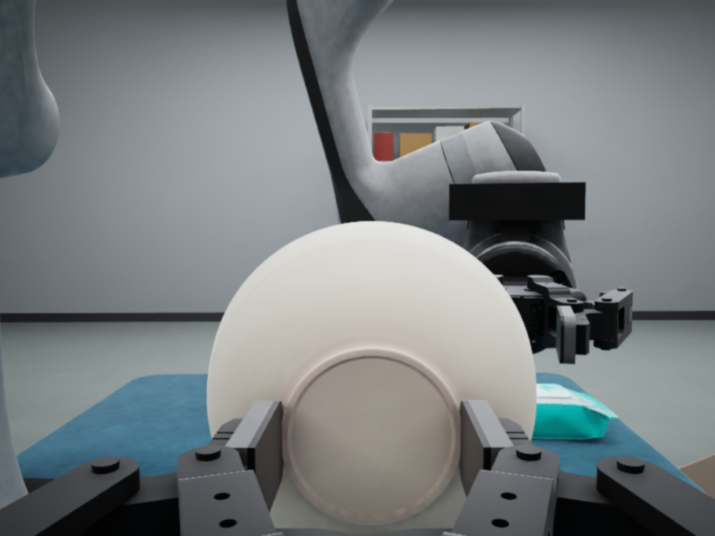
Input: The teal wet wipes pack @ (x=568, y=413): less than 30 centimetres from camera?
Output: no
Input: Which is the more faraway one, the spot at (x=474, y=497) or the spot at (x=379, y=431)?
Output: the spot at (x=379, y=431)
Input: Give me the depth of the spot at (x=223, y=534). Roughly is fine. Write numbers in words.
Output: nine centimetres
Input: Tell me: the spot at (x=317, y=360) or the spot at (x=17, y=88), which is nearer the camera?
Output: the spot at (x=317, y=360)
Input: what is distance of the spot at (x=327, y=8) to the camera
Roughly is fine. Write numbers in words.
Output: forty-seven centimetres
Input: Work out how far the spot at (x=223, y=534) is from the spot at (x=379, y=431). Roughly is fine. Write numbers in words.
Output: nine centimetres
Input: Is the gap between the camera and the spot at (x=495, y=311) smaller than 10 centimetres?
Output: no
